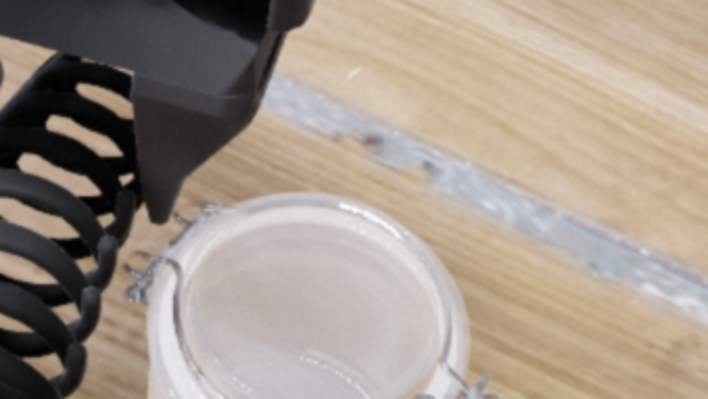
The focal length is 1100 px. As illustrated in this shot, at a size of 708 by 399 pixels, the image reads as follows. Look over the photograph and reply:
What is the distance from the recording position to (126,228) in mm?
228

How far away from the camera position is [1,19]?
0.174m

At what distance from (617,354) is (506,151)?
0.312 ft

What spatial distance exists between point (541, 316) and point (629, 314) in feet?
0.110

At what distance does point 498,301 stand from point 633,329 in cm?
5.0

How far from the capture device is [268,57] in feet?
0.598

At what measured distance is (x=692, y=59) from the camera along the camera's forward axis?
1.600 feet

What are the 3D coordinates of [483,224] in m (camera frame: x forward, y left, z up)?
(0.408, -0.048, -0.009)

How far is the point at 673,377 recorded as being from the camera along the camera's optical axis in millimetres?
378

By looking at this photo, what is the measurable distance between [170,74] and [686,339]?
0.270m

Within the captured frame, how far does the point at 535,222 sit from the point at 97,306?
9.28 inches

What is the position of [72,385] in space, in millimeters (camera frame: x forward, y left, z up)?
(205, 52, -34)

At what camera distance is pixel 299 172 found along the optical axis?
409 millimetres

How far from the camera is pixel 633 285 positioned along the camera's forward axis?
0.401m

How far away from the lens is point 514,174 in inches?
16.78

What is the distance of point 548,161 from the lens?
0.433 m

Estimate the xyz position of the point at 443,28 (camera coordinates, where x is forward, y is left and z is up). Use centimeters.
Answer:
(47.3, -3.9, 7.4)
